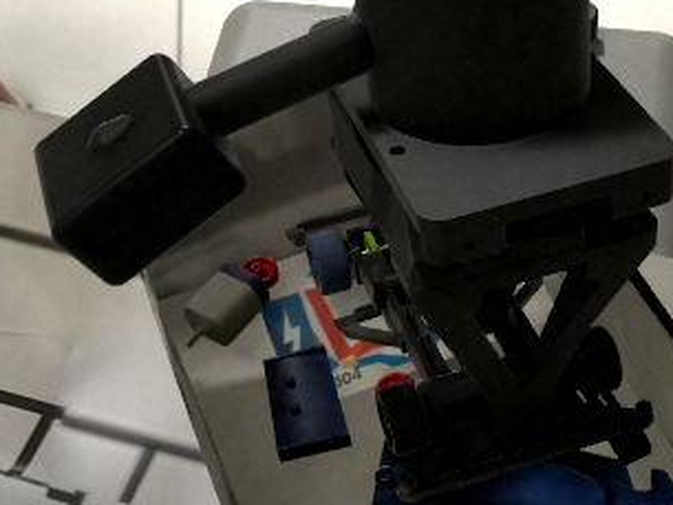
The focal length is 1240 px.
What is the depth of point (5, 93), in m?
1.060
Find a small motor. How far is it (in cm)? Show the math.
Pixel: (234, 301)
Edges: (187, 346), (255, 274)
Apparent span = √((255 − 187)² + (346 − 274)²) = 99 px
True span ≈ 3.4 cm
Distance from the camera = focal length × true span / apparent span = 1240 × 3.4 / 99 = 42.6 cm
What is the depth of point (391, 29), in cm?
28.3
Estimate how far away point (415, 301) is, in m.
0.305
